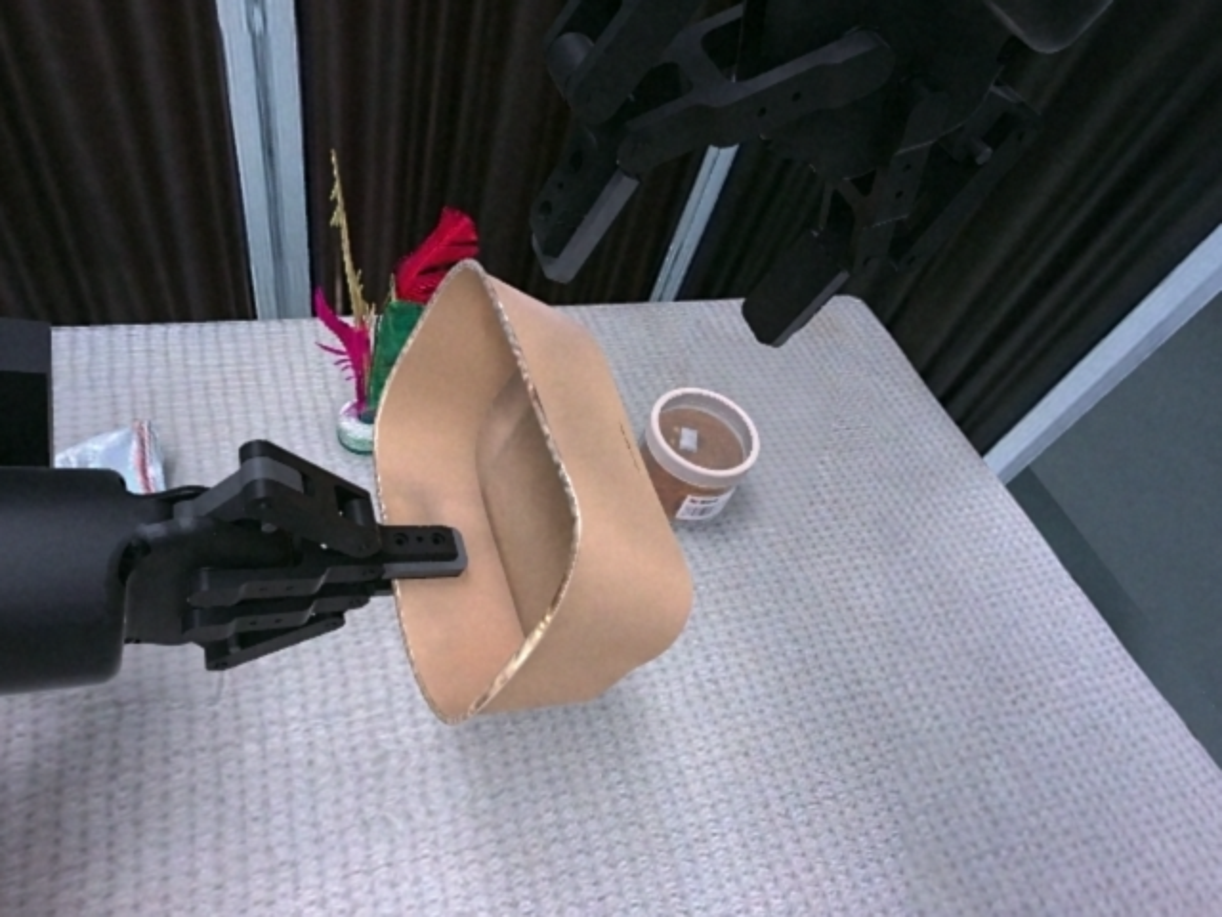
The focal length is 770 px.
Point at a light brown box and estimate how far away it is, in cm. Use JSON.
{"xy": [463, 436], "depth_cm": 38.2}
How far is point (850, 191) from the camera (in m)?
0.238
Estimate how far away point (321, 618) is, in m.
0.324
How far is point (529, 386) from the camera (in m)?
0.261
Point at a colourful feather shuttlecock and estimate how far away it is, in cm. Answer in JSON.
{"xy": [369, 394], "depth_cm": 51.6}
